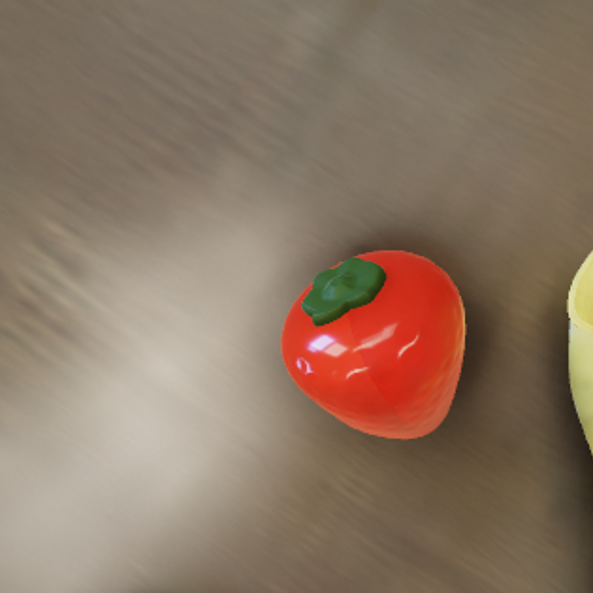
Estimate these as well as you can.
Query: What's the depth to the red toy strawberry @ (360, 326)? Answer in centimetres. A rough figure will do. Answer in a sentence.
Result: Measured from the camera, the red toy strawberry @ (360, 326) is 18 cm away.
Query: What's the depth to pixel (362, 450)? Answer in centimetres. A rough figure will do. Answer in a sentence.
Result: Measured from the camera, pixel (362, 450) is 23 cm away.
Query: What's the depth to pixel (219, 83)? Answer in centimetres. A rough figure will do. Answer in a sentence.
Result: Measured from the camera, pixel (219, 83) is 22 cm away.
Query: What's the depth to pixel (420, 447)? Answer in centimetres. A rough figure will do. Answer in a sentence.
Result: Measured from the camera, pixel (420, 447) is 22 cm away.
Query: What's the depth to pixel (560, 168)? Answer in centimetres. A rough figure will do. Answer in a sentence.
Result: Measured from the camera, pixel (560, 168) is 20 cm away.
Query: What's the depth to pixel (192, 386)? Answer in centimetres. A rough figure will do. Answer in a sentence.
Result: Measured from the camera, pixel (192, 386) is 23 cm away.
